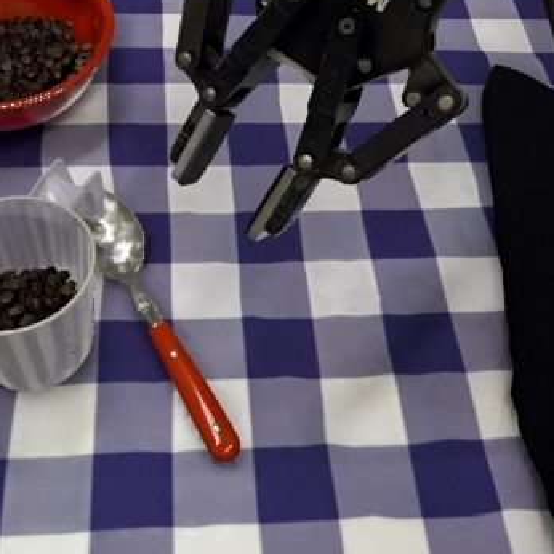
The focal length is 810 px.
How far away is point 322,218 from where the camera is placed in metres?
0.547

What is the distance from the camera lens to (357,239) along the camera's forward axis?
540mm

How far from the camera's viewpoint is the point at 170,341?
0.478 m

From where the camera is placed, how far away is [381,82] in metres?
0.623

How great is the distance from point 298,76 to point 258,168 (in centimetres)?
10.1

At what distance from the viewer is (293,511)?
442 millimetres

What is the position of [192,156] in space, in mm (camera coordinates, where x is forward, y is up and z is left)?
(352, 53, 37)

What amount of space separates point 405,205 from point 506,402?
148 millimetres

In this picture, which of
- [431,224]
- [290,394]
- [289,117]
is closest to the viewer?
[290,394]

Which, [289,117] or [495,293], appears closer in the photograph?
[495,293]

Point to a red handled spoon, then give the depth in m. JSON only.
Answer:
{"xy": [215, 434], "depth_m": 0.450}

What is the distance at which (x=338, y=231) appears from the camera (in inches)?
21.34

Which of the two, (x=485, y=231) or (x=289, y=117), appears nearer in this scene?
(x=485, y=231)

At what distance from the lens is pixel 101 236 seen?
1.685ft

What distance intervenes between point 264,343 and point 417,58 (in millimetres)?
228

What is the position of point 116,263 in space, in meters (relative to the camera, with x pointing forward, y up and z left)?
(0.511, 0.009, 0.102)

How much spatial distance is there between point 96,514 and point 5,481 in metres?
0.052

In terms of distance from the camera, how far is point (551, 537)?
448 mm
